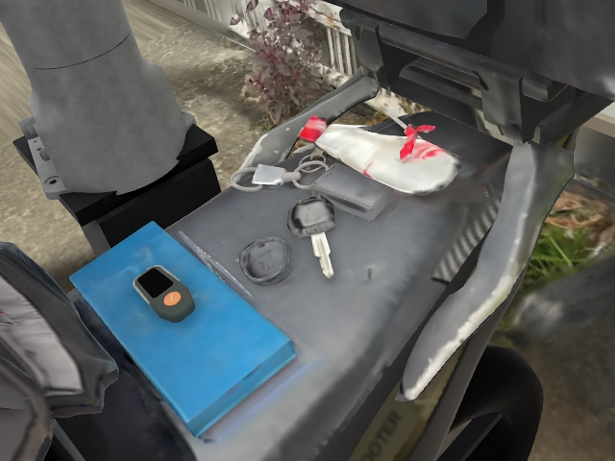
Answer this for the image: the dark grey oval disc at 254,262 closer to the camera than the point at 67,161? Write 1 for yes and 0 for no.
1

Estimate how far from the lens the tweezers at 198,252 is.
It's roughly 502 millimeters from the lens.

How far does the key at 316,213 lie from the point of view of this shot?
Looks like 499 millimeters.

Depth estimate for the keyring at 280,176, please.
The camera is 544 millimeters from the keyring at 280,176.

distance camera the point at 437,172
Maybe 474 millimeters.

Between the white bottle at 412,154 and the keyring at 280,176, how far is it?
It comes to 122 millimeters.

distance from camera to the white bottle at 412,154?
Roughly 478 millimeters from the viewpoint.

